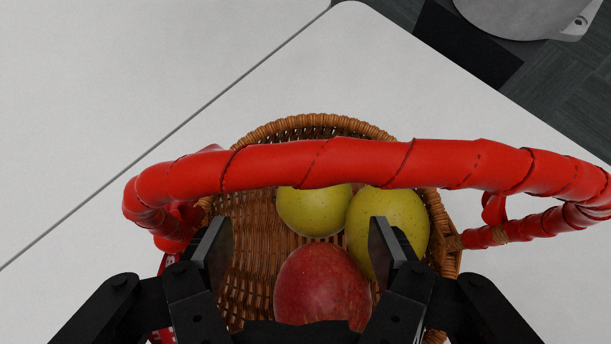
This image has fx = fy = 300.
<question>After a 0.07 m push forward along its pointing axis, is the end effector still shy of the point at 22,257? (yes/no)</question>
<answer>yes</answer>
<question>how far is the point at 176,75 off the gripper centerline, left or right (m)?</question>
<answer>0.141 left</answer>
<question>alignment move for the point at 123,253 (m)?</question>
<answer>0.159 left, then 0.081 down</answer>
<question>How far should the hand move laterally to line up with the point at 22,257 (m)?</question>
<answer>0.249 left</answer>
<question>How far away does the point at 123,253 sit from the point where this was shot (m)? Digits only.</question>
<answer>0.270</answer>
